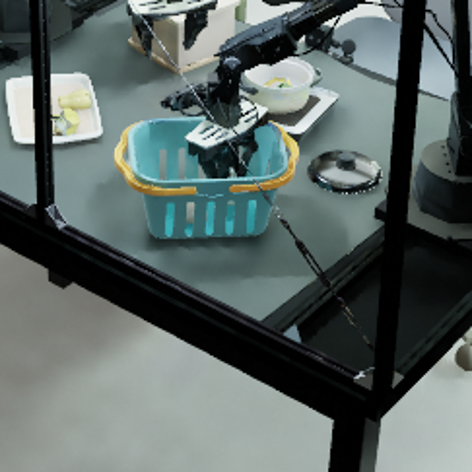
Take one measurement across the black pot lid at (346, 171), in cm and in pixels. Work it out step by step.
Real span ≈ 11.8 cm
Edge pixels: (307, 171), (380, 171)
Span in the image = 380 - 307 = 73 px
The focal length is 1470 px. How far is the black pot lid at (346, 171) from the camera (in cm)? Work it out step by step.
Depth = focal length * real span / span in the image = 1470 * 11.8 / 73 = 237.6 cm
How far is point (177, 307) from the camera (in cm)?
212.6
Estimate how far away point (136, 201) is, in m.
2.35
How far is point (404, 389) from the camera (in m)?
2.00
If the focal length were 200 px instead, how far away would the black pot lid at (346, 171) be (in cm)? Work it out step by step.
Depth = focal length * real span / span in the image = 200 * 11.8 / 73 = 32.3 cm
